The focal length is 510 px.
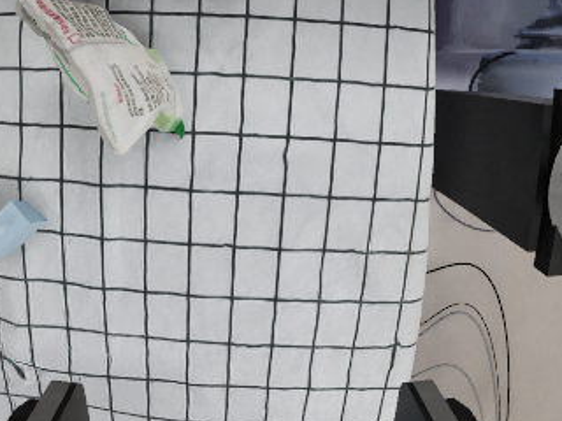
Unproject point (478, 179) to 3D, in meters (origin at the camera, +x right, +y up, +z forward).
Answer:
(0.231, 0.031, 0.565)

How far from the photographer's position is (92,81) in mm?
255

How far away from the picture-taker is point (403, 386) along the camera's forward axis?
0.11m

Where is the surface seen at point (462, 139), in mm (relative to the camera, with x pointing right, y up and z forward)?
(229, 85, 608)

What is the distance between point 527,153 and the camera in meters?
0.45

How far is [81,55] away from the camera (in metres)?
0.25

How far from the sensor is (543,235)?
1.442 ft

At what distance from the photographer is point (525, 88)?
0.74 metres

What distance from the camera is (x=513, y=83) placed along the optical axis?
741mm

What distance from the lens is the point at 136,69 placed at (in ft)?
0.96

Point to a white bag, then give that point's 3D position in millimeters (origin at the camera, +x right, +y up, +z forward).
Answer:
(148,97), at (-79, 67, 290)

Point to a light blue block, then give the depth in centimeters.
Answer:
[11, 225], 35.7 centimeters
